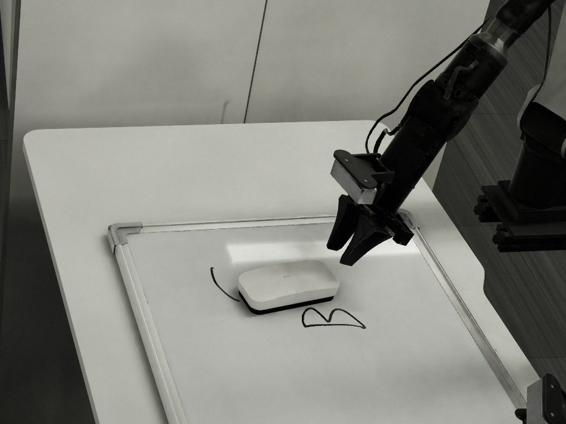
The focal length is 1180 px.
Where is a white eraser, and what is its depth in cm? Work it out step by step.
Location: (265, 284)
Opposite edges: (239, 295), (334, 276)
Apparent span = √((334 − 239)² + (295 − 276)²) = 97 px
Physical span ≈ 13.1 cm
Distance from the camera = focal length × physical span / apparent span = 1180 × 13.1 / 97 = 159.4 cm
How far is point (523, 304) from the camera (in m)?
2.851
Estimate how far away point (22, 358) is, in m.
2.103
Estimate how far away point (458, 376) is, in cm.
146.1
